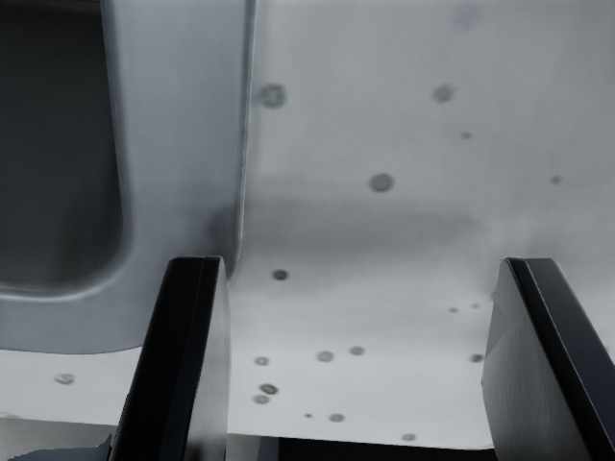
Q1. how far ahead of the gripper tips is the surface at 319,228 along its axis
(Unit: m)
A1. 0.007 metres

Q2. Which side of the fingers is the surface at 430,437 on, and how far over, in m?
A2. right 0.016 metres

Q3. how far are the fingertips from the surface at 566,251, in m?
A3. 0.030 metres

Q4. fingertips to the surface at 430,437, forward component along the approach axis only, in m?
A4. 0.017 metres

